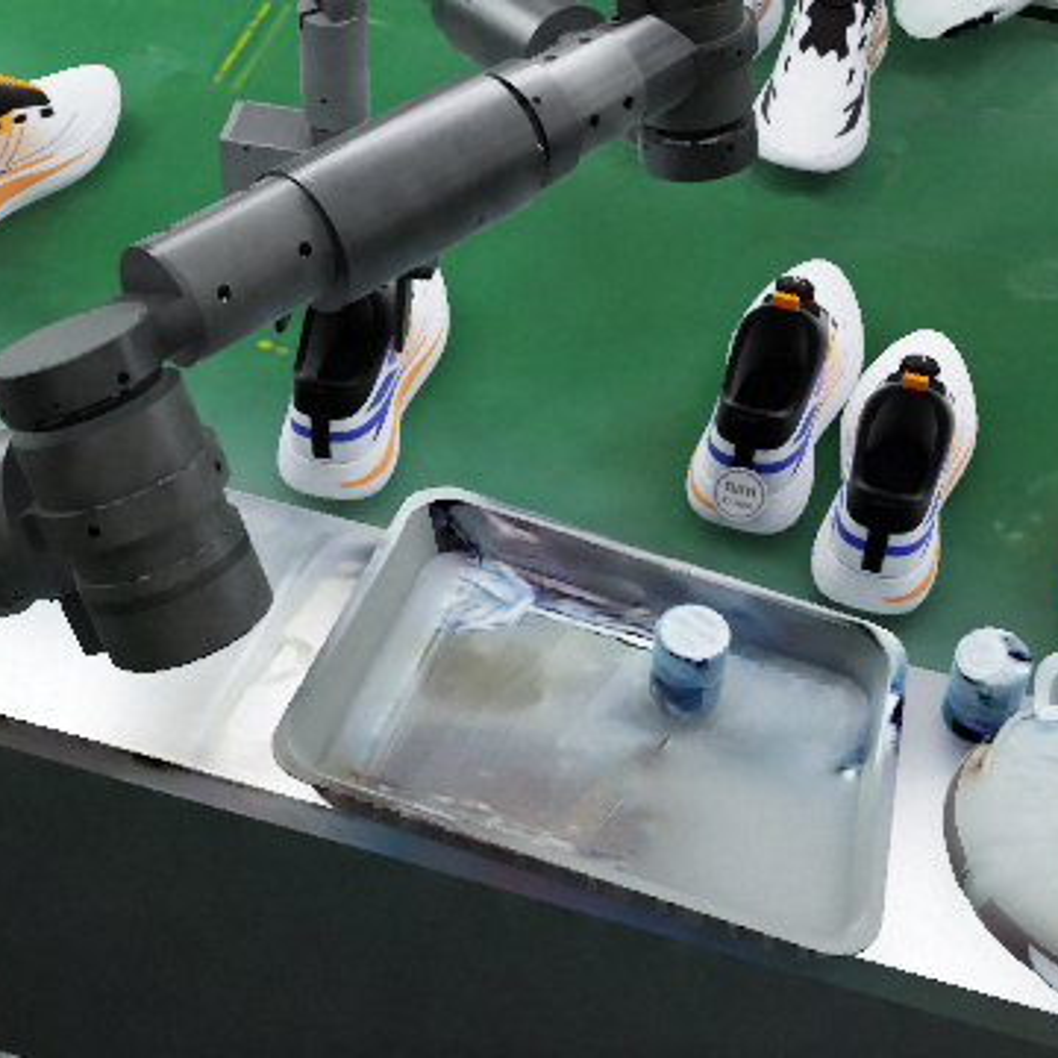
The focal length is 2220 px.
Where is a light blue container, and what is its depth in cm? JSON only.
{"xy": [980, 695], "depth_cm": 139.4}
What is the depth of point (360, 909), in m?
2.20
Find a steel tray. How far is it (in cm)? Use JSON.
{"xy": [530, 671], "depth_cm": 145.9}
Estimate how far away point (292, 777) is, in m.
1.35
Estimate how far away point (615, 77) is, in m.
1.01
